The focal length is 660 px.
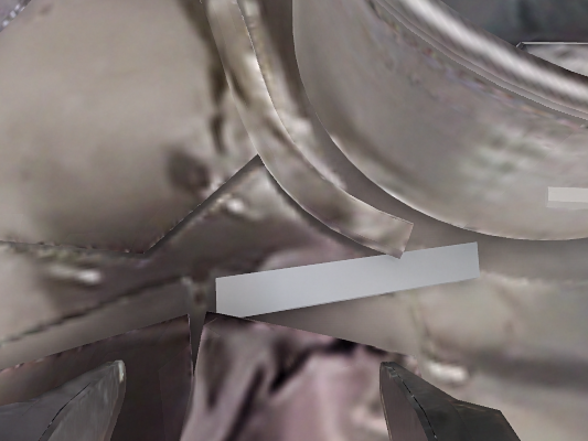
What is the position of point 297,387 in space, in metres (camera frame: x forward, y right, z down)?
(0.167, 0.001, 0.042)

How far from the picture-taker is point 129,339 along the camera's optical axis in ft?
0.612

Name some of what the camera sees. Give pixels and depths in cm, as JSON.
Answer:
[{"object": "light grey strip", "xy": [388, 277], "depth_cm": 19.8}]

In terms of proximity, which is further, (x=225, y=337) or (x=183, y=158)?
(x=183, y=158)

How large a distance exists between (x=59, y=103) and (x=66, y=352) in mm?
75

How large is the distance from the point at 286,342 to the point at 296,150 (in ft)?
0.189

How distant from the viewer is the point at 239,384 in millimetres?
166

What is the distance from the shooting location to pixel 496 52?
108 mm

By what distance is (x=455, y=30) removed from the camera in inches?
4.28

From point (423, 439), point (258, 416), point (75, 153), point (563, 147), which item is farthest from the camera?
point (75, 153)

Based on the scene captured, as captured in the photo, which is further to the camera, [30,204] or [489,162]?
[30,204]

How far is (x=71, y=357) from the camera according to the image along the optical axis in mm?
185

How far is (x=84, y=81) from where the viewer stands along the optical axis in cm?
20.1

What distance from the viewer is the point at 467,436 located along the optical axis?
0.090 m

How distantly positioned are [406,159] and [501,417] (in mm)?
89

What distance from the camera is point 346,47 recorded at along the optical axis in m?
0.150

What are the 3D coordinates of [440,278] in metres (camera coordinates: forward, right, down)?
(0.198, 0.044, 0.017)

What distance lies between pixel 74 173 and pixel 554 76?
0.456 ft
